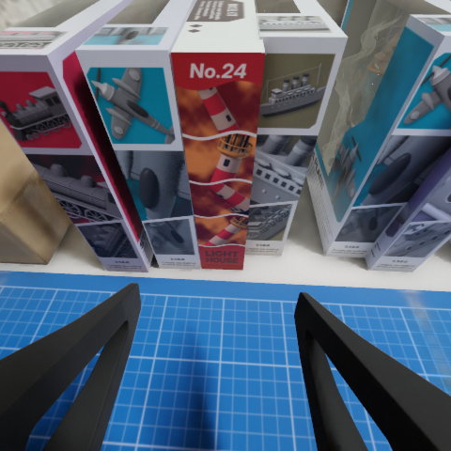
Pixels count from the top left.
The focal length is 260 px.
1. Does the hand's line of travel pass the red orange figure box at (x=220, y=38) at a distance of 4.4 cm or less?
no
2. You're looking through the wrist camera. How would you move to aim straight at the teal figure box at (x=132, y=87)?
Shift 4.1 cm to the left and 7.9 cm up.
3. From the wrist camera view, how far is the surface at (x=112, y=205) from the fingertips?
The gap is 10.6 cm.
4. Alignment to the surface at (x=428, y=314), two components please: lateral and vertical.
Move the gripper 17.2 cm to the right and 8.7 cm down.
